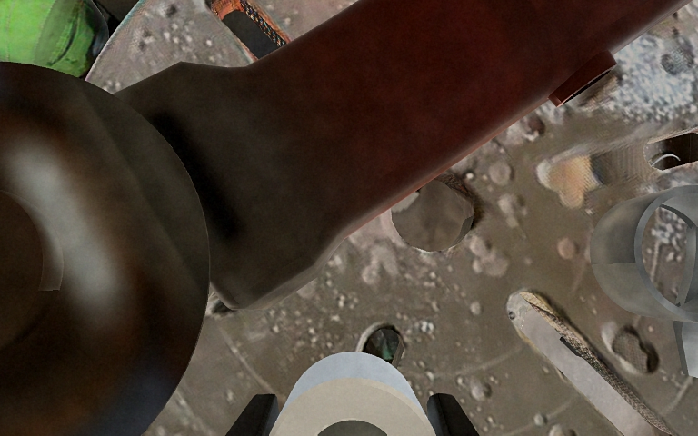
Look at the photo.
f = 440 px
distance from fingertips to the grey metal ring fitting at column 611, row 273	93 mm.
